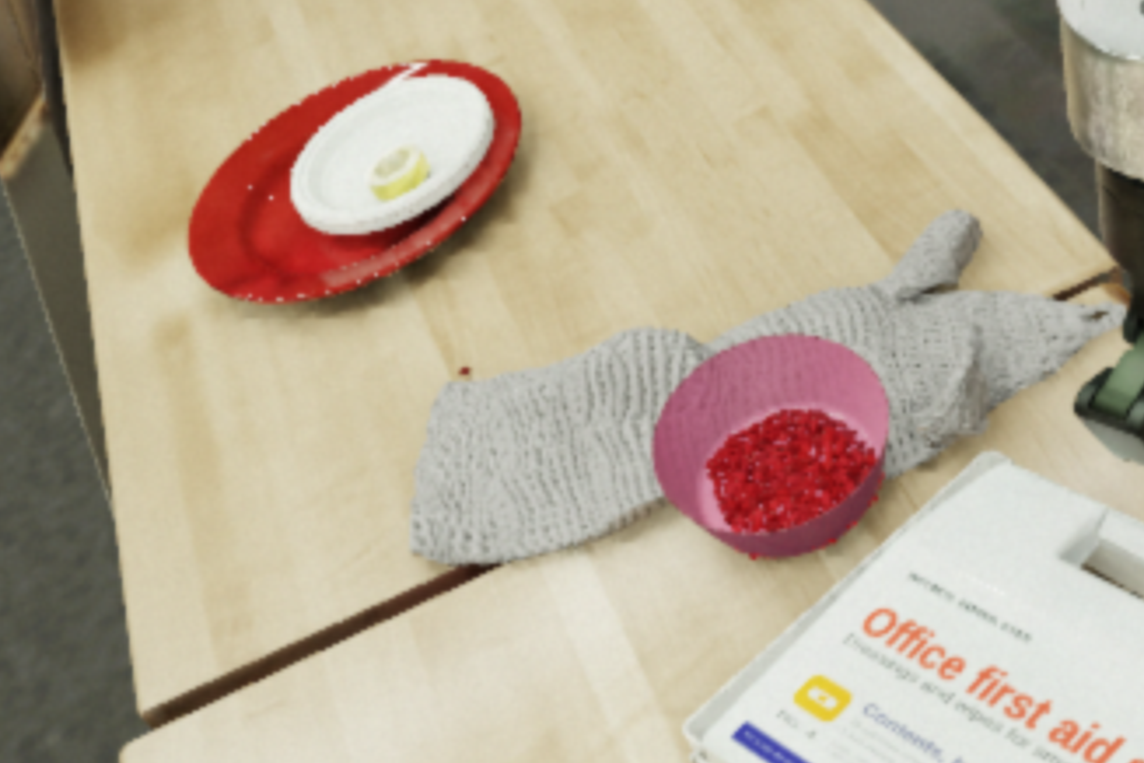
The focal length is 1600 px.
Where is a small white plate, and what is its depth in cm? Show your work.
Position in the image: (337, 159)
Opposite edges: (294, 204), (489, 107)
Apparent size = sqrt((489 - 294)**2 + (204 - 107)**2) = 218 px
Physical size ~ 15.3 cm
Distance from the camera = focal length * physical size / apparent size = 1600 * 15.3 / 218 = 112.3 cm
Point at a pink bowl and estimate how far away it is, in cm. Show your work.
Position in the image: (827, 376)
Opposite edges: (650, 444), (887, 444)
Apparent size = 887 - 650 = 237 px
Physical size ~ 11.9 cm
Distance from the camera = focal length * physical size / apparent size = 1600 * 11.9 / 237 = 80.3 cm
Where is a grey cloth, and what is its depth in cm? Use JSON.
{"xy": [498, 498], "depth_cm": 88.7}
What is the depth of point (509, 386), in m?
0.938
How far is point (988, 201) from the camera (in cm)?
91.8
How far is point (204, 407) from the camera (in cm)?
107.7
